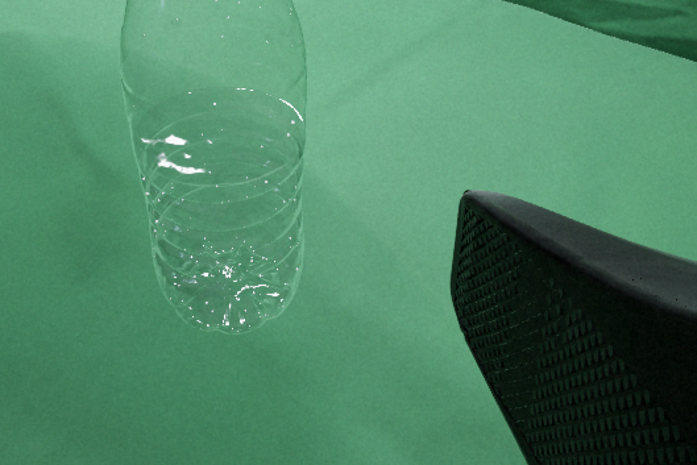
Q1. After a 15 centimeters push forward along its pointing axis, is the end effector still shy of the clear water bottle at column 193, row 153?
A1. Nope.

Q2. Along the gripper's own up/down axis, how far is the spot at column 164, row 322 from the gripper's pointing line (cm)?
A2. down by 9.6

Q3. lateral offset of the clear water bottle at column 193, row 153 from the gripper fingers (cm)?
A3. left by 1.3

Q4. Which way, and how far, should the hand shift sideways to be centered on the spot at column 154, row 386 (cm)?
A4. left by 3.3

